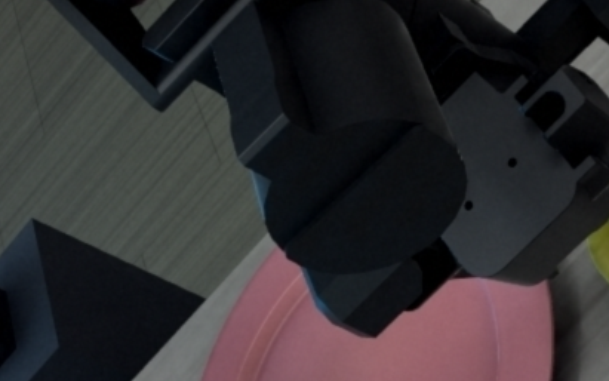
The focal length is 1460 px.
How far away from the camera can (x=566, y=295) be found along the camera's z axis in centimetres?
65.3

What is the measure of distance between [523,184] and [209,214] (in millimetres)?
1712

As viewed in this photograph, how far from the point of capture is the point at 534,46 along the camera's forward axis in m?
0.51

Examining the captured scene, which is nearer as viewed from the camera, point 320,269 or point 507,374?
point 320,269

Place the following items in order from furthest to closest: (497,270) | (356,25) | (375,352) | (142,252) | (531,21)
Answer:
(142,252)
(375,352)
(531,21)
(497,270)
(356,25)

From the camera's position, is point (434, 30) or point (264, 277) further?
point (264, 277)

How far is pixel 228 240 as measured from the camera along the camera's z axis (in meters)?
2.09

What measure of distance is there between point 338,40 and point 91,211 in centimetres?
205.5

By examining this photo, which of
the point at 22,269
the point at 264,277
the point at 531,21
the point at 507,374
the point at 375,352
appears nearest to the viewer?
the point at 531,21

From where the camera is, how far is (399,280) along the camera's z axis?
1.729 ft

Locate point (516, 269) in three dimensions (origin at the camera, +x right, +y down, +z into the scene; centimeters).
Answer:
(6.7, 2.5, 46.1)

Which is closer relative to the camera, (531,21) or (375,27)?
(375,27)

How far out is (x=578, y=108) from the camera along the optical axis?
438 mm

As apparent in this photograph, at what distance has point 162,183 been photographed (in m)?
2.29

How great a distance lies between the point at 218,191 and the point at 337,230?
176.2cm

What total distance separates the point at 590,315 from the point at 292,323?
0.19 metres

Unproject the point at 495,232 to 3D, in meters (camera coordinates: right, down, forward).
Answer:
(0.060, 0.013, 0.459)

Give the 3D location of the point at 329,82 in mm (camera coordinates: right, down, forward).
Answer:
(7, -29, 393)

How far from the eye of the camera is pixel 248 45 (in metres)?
0.40

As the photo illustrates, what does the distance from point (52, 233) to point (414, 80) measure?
71.4cm

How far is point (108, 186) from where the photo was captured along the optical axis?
2415mm

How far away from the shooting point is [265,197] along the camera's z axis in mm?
392

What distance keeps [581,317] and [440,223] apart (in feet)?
0.82
